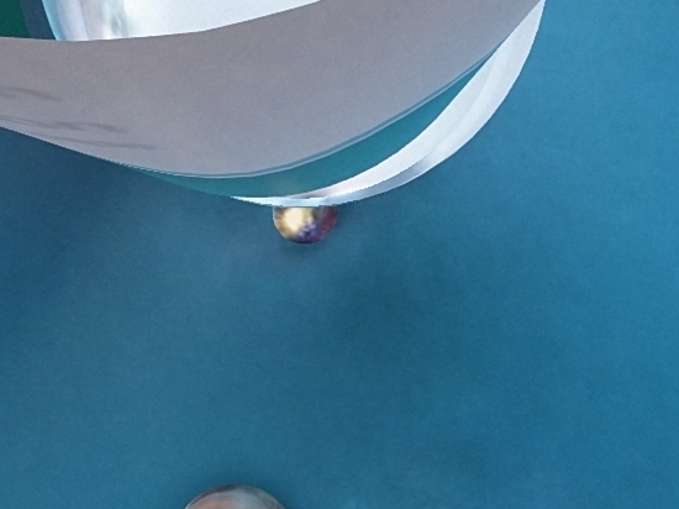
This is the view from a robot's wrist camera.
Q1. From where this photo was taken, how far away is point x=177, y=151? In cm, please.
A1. Estimated at 4 cm.

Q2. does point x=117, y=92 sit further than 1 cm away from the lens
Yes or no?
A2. Yes

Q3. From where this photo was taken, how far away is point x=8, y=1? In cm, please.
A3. About 8 cm from the camera.

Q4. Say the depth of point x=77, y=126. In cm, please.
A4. Around 3 cm.

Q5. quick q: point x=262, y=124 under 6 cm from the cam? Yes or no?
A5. Yes

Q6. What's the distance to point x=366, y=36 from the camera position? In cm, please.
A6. The camera is 2 cm from point x=366, y=36.

